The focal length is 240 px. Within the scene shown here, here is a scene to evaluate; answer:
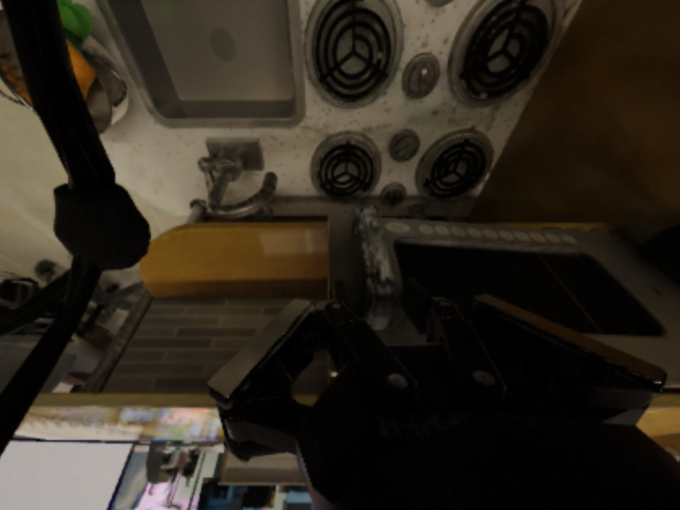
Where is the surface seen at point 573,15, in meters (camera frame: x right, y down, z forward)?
(0.293, -0.298, 0.365)

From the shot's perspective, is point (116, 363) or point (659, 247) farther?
point (116, 363)

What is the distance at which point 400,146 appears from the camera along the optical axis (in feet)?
1.475

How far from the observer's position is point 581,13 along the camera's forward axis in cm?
35.5

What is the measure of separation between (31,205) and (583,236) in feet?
6.424

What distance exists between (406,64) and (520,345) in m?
0.415

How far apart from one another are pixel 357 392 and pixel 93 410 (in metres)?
0.183

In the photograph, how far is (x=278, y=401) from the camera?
6.7 centimetres

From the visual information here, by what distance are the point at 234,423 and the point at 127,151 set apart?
0.565m

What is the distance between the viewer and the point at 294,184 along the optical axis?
0.497 metres

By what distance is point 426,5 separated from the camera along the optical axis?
347 mm

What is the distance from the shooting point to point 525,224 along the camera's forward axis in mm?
284

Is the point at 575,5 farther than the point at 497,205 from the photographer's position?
No

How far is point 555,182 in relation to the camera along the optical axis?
1.201 ft

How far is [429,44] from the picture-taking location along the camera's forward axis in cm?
37.2

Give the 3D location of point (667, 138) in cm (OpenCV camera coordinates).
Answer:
(30.0, -10.2, 25.8)

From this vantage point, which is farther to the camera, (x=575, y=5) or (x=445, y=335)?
(x=575, y=5)

